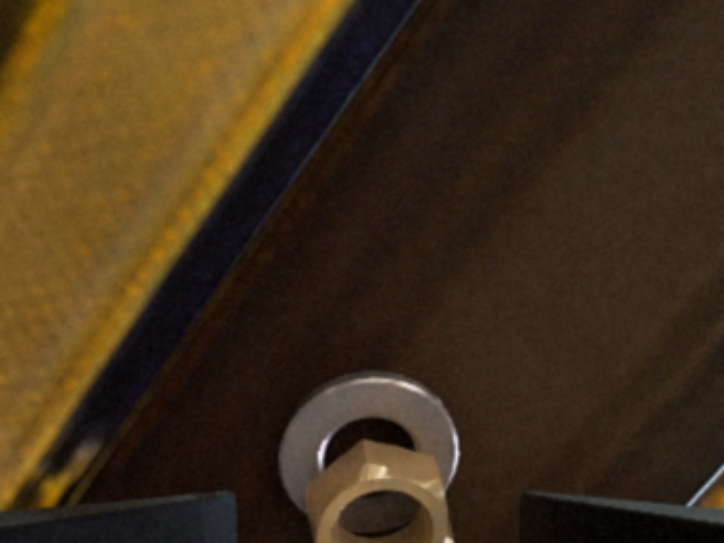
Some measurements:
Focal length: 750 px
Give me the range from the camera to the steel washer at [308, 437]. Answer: About 9 centimetres
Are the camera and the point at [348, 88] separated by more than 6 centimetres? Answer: Yes
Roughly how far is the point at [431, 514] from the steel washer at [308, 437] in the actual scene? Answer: About 2 centimetres
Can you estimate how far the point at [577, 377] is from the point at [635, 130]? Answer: About 3 centimetres
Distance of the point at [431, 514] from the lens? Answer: About 9 centimetres
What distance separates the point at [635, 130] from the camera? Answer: About 9 centimetres
